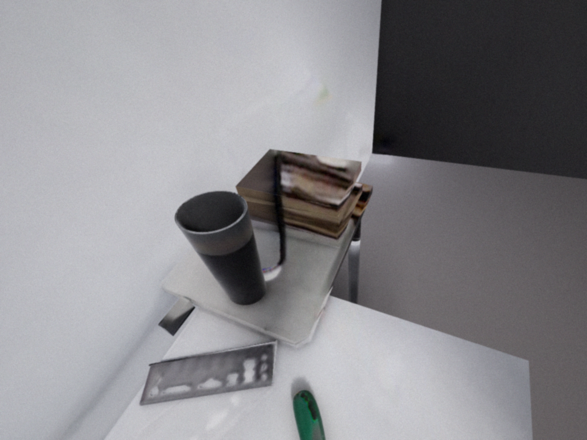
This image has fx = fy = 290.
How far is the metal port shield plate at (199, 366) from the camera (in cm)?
36.6
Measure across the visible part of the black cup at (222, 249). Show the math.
Real span ≈ 7.2 cm
Edge pixels: (204, 263), (252, 229)
Span in the image = √((252 - 204)² + (263 - 229)²) = 59 px
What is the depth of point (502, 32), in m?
1.271
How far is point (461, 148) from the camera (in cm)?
168.4
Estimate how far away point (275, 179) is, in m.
0.481
